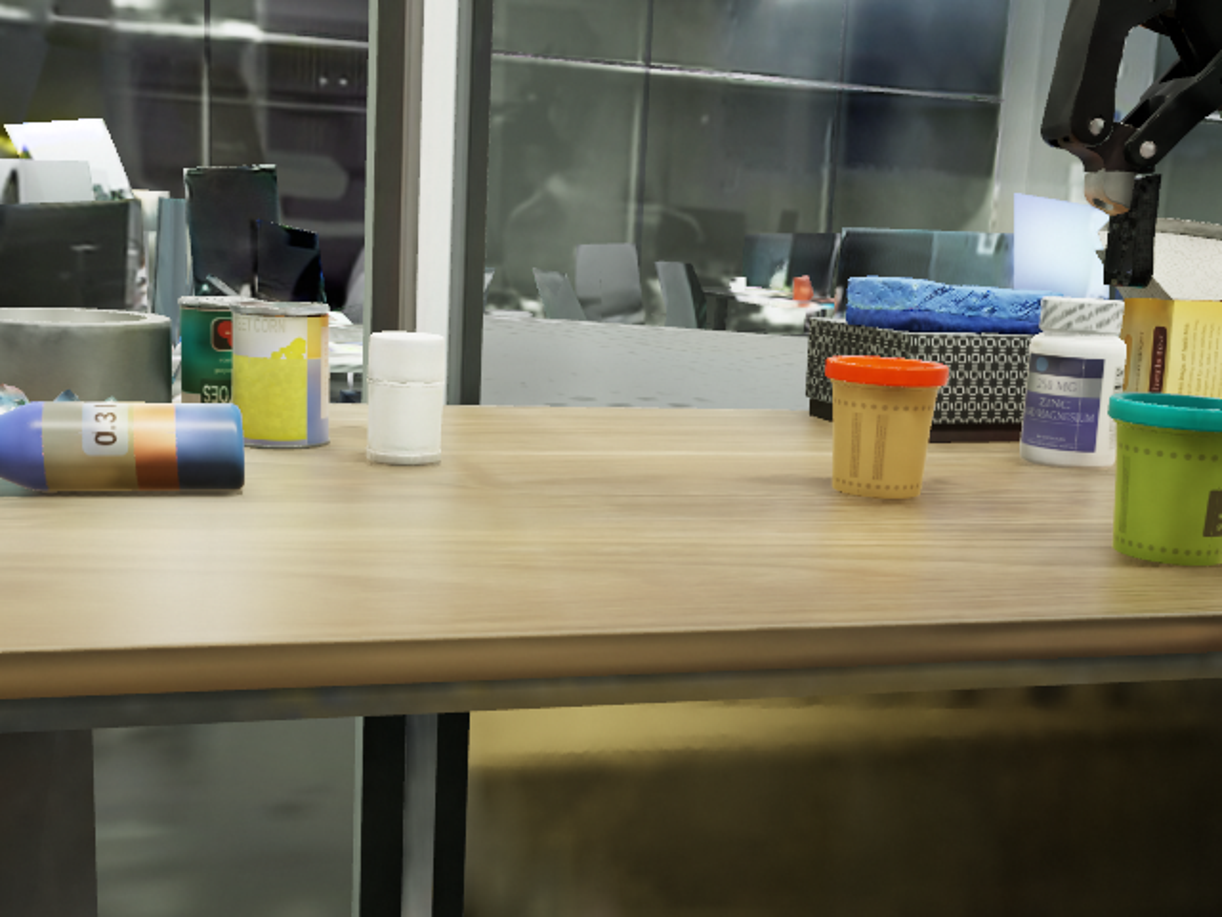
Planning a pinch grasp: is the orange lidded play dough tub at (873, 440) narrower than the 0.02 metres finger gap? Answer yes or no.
no
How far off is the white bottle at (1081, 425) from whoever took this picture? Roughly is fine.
about 0.66 metres
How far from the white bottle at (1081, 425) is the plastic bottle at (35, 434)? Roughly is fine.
about 0.47 metres
